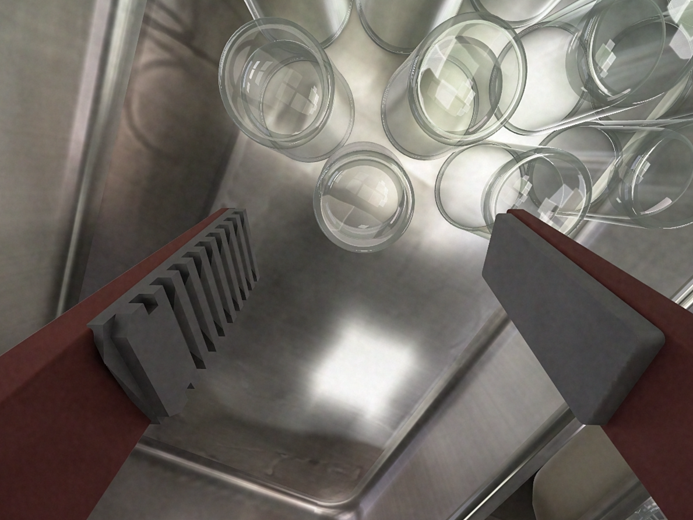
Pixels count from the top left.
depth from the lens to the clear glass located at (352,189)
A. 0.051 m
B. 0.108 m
B
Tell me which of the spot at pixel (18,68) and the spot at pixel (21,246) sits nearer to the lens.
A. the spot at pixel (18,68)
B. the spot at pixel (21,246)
A
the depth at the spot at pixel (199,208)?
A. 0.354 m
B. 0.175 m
B
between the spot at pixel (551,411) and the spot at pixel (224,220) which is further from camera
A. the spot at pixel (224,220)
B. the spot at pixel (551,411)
B
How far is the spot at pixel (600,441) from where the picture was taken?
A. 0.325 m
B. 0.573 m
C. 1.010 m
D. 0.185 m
D
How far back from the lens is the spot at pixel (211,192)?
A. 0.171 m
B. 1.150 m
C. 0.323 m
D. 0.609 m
A
